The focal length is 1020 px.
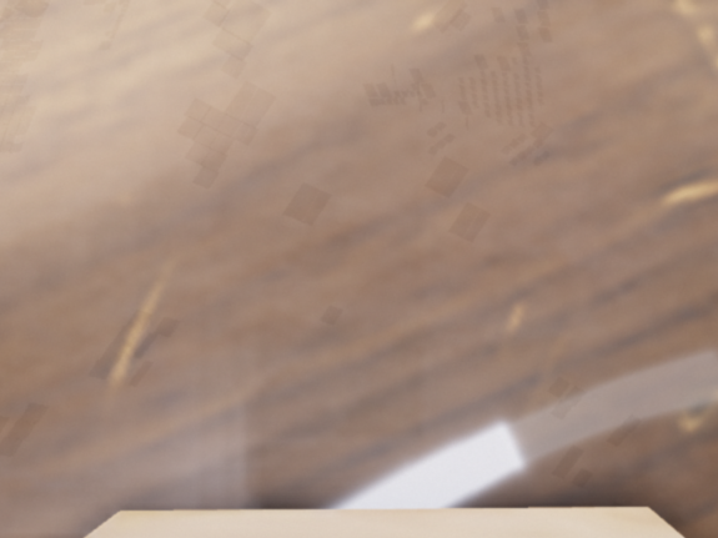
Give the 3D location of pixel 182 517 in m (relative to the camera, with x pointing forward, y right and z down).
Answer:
(0.098, -0.017, 0.024)

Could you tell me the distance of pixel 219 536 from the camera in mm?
90

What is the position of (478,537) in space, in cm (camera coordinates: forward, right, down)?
(8.8, 1.0, 2.3)

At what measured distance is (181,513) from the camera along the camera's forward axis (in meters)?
0.100

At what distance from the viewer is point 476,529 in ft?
0.298

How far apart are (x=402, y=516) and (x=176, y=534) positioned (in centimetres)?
2.1

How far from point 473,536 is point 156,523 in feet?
0.098

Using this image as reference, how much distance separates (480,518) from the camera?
96 mm

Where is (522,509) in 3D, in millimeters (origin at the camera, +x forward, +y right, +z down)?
(99, 16, 24)

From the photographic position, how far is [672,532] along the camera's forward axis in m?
0.089

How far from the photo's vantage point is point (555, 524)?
9.2cm

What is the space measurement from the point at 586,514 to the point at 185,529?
0.123 feet

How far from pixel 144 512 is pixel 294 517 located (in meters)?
0.015

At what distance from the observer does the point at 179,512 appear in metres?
0.100

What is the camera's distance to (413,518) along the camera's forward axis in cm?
9.6

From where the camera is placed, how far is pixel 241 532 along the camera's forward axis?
0.091m

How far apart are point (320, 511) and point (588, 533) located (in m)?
0.026
